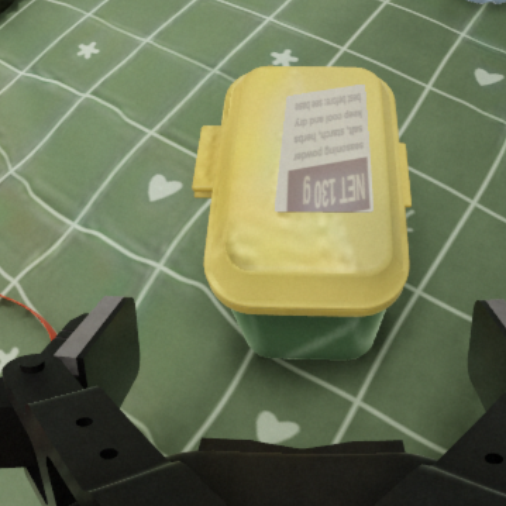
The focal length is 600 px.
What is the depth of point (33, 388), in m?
0.093
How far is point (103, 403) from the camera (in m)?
0.082
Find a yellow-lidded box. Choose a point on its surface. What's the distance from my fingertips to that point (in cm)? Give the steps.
Where the fingertips would meet: pixel (304, 327), depth ≈ 15.1 cm
Yellow-lidded box: pixel (320, 128), depth ≈ 18.1 cm
Forward = object depth - fingertip depth = 18.1 - 15.1 = 3.0 cm
Right of the fingertips ≈ 0.6 cm
Down from the fingertips ≈ -5.4 cm
Straight-line distance = sqrt(forward^2 + right^2 + down^2) = sqrt(3.0^2 + 0.6^2 + (-5.4)^2) = 6.2 cm
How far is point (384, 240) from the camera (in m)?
0.159
